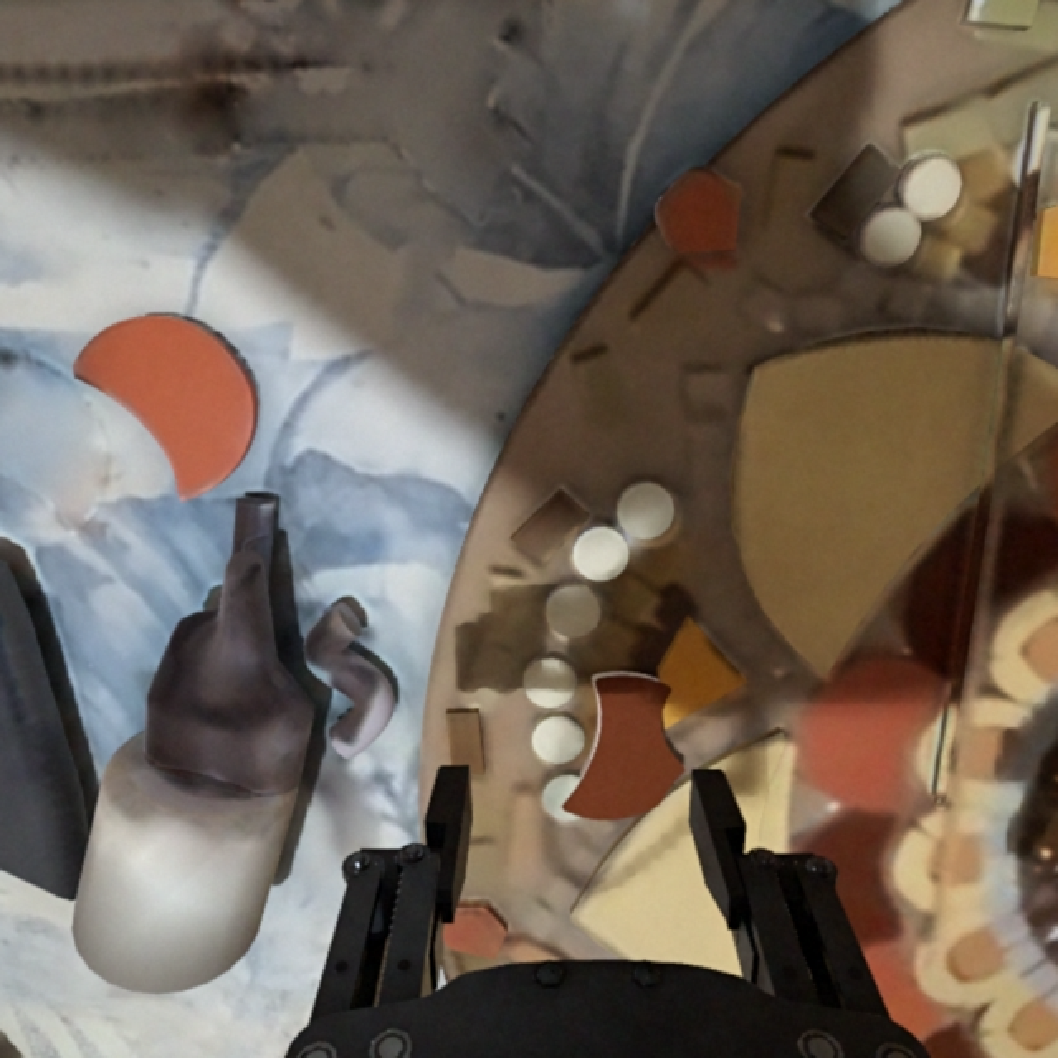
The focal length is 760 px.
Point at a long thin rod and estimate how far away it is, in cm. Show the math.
Pixel: (1019, 266)
Edge pixels: (937, 809), (1044, 102)
Span in the image = √((1044 − 937)² + (809 − 102)²) = 715 px
True span ≈ 18.8 cm
Depth = focal length × true span / span in the image = 760 × 18.8 / 715 = 20.0 cm
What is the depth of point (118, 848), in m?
0.196
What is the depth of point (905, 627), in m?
0.217
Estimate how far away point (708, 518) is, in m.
0.209
